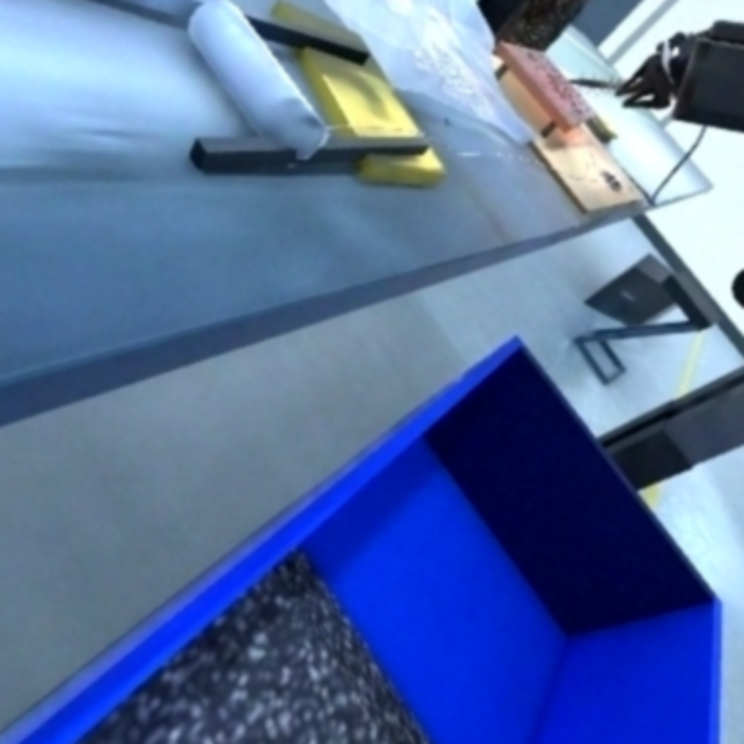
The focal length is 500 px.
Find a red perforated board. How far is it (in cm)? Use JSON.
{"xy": [534, 68], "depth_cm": 72.9}
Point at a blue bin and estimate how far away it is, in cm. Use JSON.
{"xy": [440, 573], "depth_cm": 62.4}
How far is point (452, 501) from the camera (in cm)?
70.4
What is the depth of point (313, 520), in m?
0.318
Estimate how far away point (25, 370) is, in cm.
14.2
